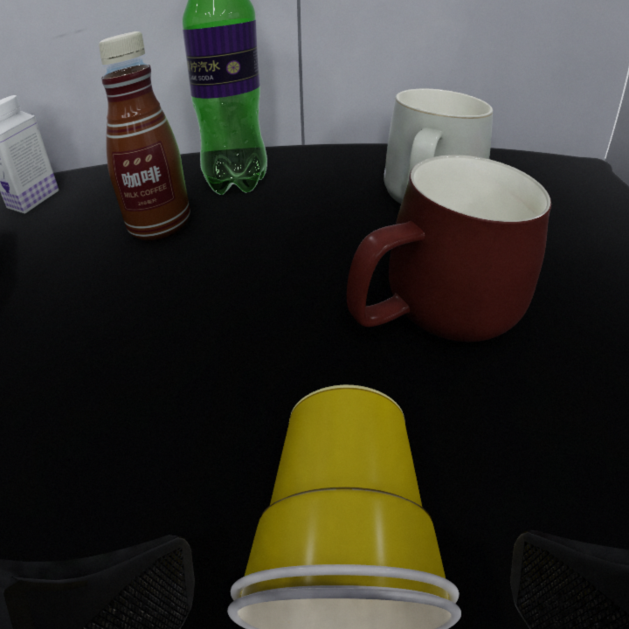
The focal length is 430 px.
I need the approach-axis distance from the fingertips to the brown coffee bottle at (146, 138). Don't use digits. one hundred forty-two millimetres
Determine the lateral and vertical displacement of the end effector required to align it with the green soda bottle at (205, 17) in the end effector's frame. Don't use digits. left by one hundred five millimetres, up by three hundred eighteen millimetres
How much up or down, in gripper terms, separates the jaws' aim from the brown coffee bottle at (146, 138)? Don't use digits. up by two hundred nineteen millimetres
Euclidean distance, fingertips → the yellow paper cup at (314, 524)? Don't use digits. twenty millimetres
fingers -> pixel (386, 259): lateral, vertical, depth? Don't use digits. right by thirty-one millimetres, up by one hundred thirty-nine millimetres, forward by one hundred ninety-five millimetres
